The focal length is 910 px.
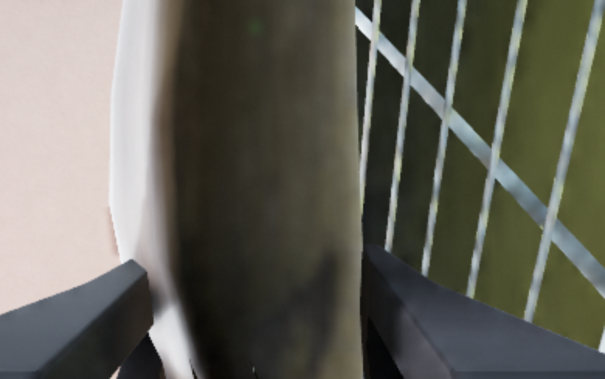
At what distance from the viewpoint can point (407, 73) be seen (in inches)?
9.78

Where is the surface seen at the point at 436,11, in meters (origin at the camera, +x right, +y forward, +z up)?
(0.046, 0.318, 0.062)

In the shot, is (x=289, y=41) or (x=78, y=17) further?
(x=78, y=17)

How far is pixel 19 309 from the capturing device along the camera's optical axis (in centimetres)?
11.3

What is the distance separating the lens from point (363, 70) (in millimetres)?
320

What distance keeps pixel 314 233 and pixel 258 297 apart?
0.026 meters

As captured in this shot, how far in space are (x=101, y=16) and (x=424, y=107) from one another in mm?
385

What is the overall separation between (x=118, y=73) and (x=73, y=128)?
0.497m

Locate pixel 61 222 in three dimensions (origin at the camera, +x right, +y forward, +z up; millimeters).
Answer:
(-160, 604, -22)

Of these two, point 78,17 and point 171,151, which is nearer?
point 171,151

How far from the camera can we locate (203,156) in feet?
0.361

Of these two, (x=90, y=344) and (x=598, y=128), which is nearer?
(x=90, y=344)

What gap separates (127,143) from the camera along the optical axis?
0.138 metres

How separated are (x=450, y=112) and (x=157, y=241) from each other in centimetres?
12.8

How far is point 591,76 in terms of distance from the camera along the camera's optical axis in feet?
1.153

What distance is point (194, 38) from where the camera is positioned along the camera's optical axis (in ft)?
0.353

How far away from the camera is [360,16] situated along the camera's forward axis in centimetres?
28.6
